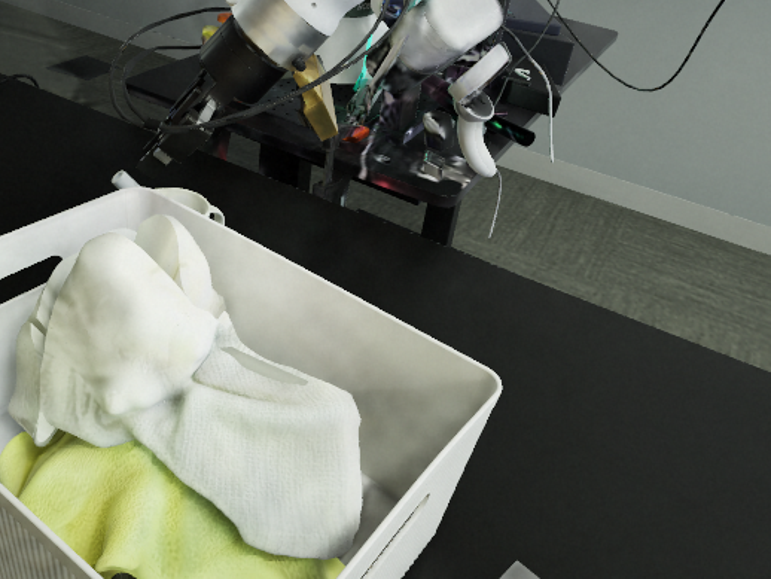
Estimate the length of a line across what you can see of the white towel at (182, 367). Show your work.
True size ≈ 27.9 cm
Endpoints: (37, 300), (359, 450)
Size in pixels = sqrt((359 - 37)^2 + (450 - 300)^2) = 355 px
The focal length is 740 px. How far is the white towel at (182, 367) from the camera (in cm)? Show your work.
Distance from the camera = focal length * true size / size in pixels = 740 * 27.9 / 355 = 58.2 cm
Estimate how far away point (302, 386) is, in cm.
58.8
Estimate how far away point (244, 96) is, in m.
0.701
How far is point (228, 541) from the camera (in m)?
0.537
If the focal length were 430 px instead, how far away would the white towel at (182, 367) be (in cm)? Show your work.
Distance from the camera = focal length * true size / size in pixels = 430 * 27.9 / 355 = 33.8 cm
